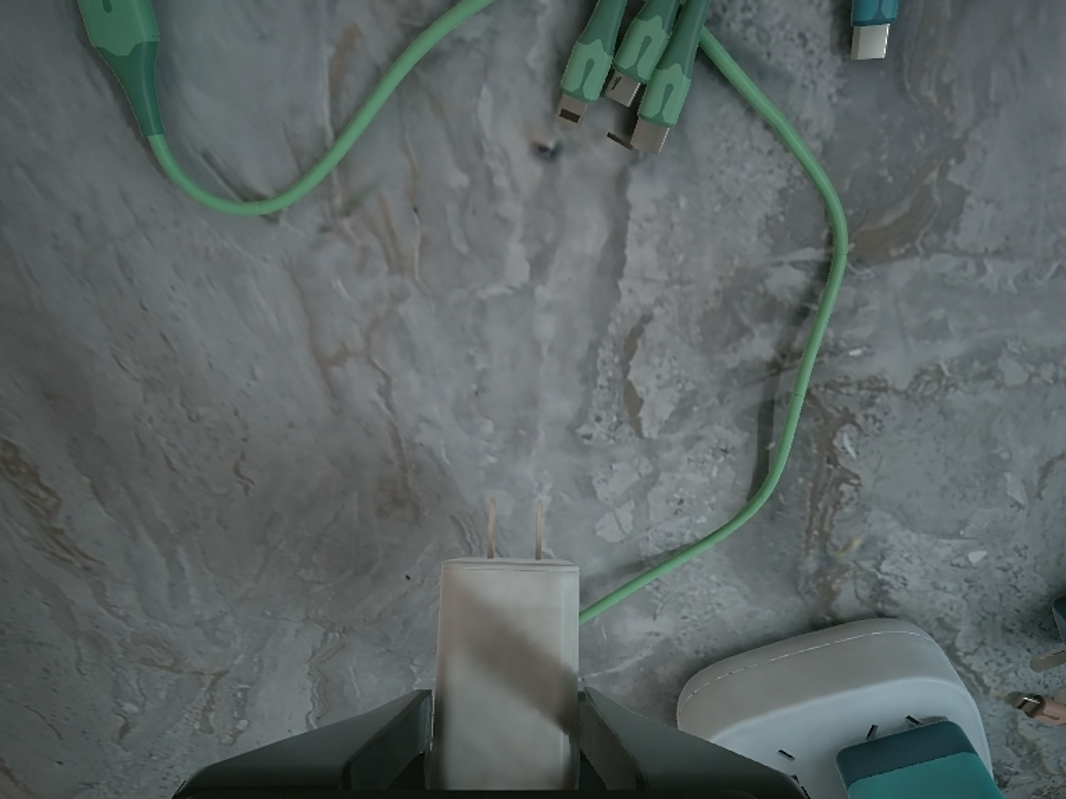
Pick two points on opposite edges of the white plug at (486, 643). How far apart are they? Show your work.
Real span: about 3.0 cm
Edge pixels: (437, 643), (578, 645)
Span in the image = sqrt((578 - 437)^2 + (645 - 643)^2) = 141 px
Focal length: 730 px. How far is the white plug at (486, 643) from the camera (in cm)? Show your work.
Distance = focal length * real span / span in the image = 730 * 3.0 / 141 = 15.5 cm
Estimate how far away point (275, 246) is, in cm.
19.7
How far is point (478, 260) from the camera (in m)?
0.198
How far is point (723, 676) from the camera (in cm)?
25.5
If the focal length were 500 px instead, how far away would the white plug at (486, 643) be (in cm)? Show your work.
Distance = focal length * real span / span in the image = 500 * 3.0 / 141 = 10.6 cm
